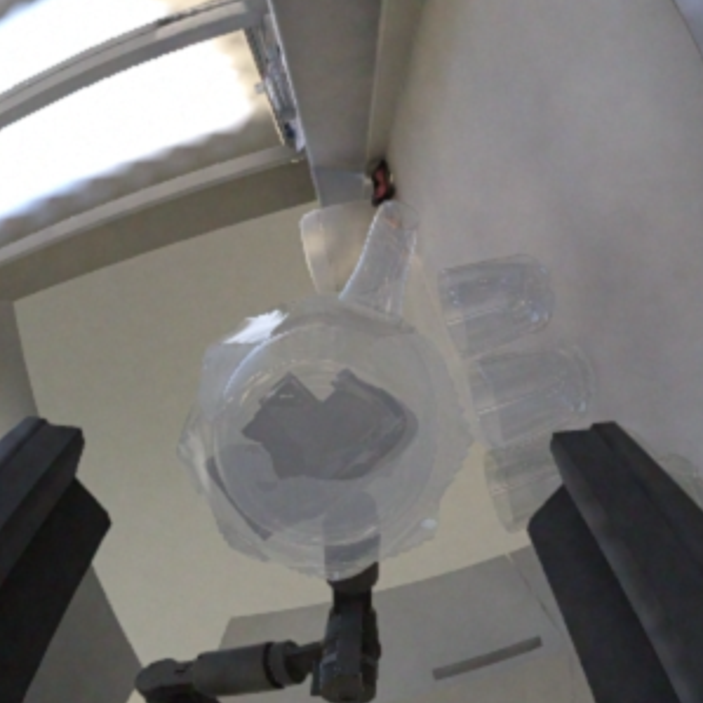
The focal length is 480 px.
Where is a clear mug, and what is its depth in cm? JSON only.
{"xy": [353, 417], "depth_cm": 9.4}
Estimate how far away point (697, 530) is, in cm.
4.3
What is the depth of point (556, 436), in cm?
6.7
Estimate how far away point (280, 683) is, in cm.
47.9
